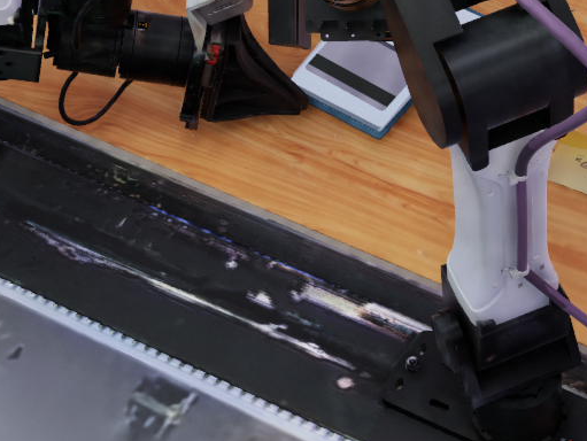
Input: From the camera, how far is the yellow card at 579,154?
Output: ~5.0 ft
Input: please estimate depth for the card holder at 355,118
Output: ~5.1 ft
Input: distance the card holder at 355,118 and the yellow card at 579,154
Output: ~0.6 ft
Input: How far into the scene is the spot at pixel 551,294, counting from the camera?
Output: ~4.0 ft
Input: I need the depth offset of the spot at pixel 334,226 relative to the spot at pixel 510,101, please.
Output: ~1.5 ft
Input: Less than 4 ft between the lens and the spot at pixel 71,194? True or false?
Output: false
